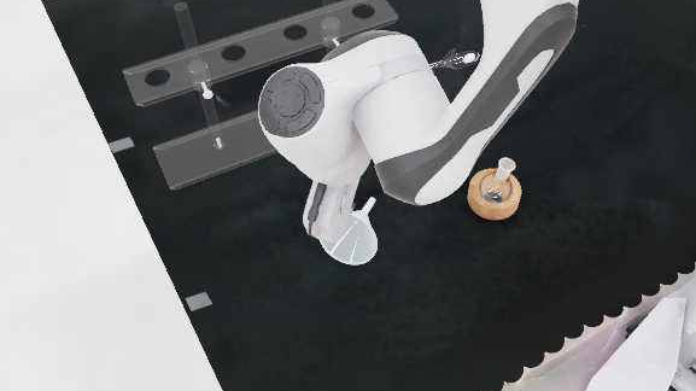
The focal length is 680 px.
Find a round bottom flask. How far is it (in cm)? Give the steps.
Pixel: (489, 188)
Edge pixels: (484, 199), (516, 165)
Size in the image = sqrt((516 - 484)**2 + (199 - 165)**2) = 47 px
True size ~ 7.3 cm
Distance from the camera = focal length * true size / size in the image = 680 * 7.3 / 47 = 105.6 cm
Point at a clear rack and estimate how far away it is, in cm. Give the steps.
Pixel: (205, 70)
Edge pixels: (178, 96), (398, 14)
Size in the image = sqrt((398 - 178)**2 + (96 - 14)**2) = 235 px
True size ~ 34.8 cm
Distance from the camera = focal length * true size / size in the image = 680 * 34.8 / 235 = 100.7 cm
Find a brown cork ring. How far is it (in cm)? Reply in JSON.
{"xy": [475, 199], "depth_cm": 102.3}
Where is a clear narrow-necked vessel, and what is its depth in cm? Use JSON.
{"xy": [467, 53], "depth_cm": 125.3}
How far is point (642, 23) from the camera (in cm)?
131.7
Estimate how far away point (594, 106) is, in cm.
118.3
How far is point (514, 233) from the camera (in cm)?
102.4
